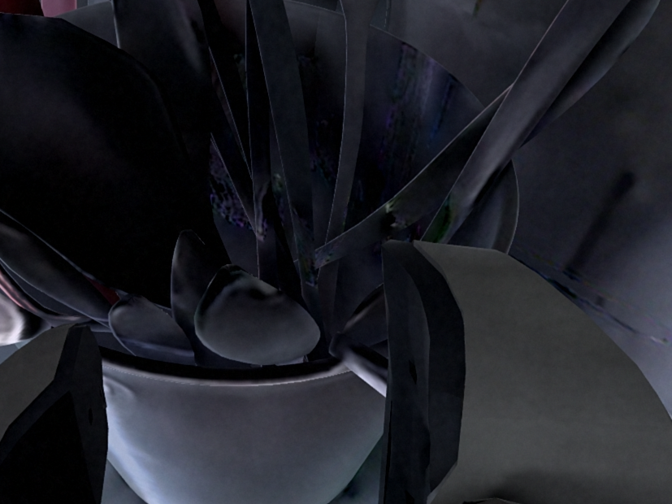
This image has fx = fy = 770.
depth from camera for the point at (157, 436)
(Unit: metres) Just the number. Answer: 0.174
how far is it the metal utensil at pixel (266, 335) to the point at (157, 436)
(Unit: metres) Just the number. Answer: 0.097
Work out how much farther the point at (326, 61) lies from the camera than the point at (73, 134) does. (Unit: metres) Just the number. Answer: 0.123
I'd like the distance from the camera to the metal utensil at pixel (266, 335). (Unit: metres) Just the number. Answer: 0.088
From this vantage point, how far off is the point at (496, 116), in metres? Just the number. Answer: 0.191
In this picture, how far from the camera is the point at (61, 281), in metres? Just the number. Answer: 0.135
